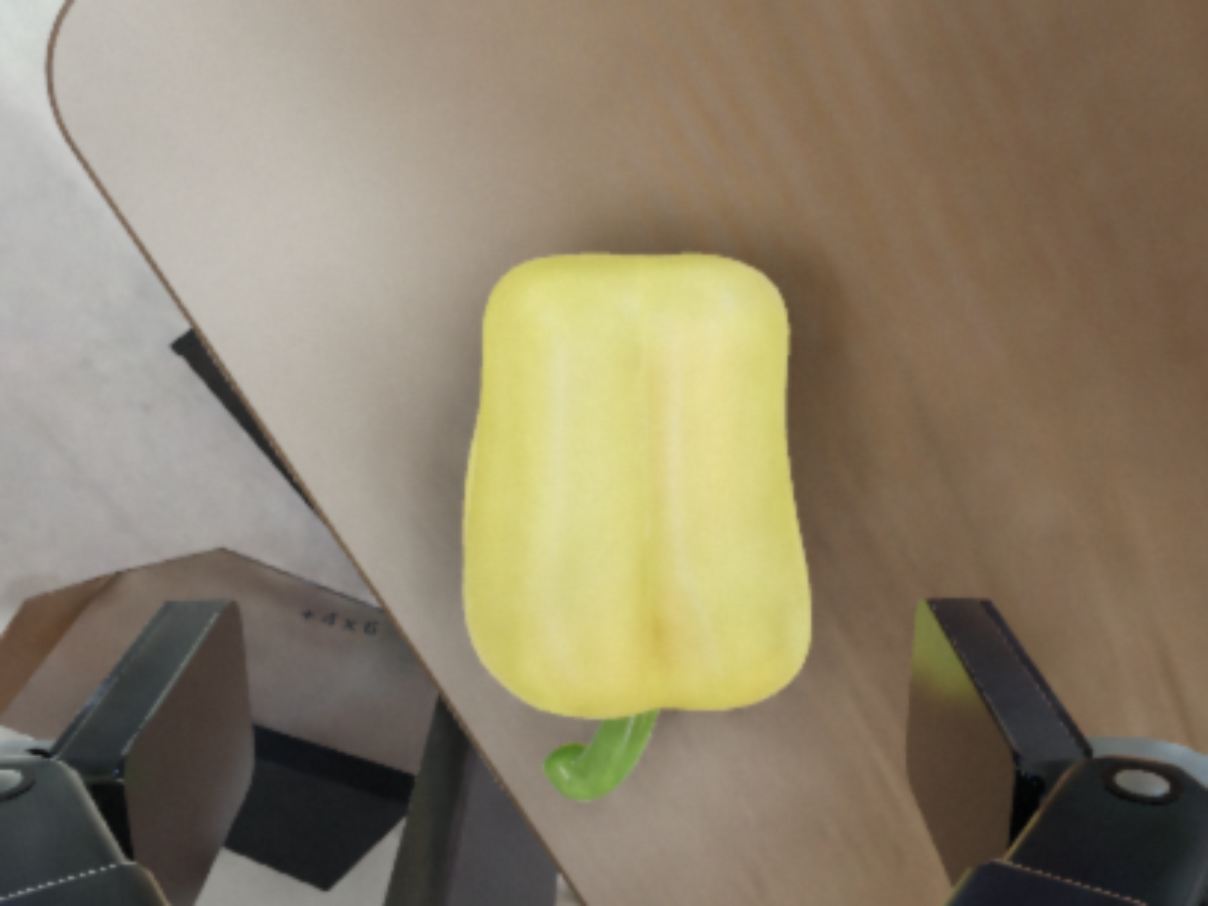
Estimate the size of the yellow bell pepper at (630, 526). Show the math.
Physical span ≈ 6.4 cm
Edges: (608, 254), (648, 737)
Apparent span = √((648 - 608)² + (737 - 254)²) = 485 px
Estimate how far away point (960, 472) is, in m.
0.206
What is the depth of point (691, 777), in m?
0.223
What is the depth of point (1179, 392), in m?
0.202
